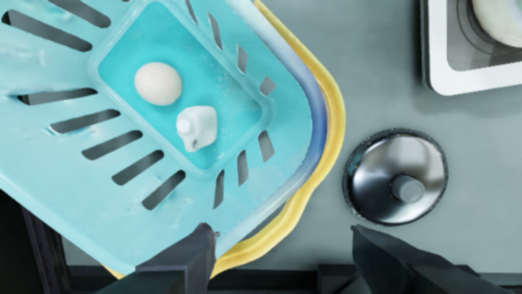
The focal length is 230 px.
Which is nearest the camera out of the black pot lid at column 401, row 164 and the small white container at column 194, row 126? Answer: Looking at the black pot lid at column 401, row 164 and the small white container at column 194, row 126, what sits nearer the lens is the small white container.
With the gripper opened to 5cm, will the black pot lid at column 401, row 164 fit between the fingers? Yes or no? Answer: no
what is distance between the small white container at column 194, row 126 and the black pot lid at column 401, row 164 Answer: Measured in 3D, the distance from the small white container at column 194, row 126 to the black pot lid at column 401, row 164 is 21.7cm.
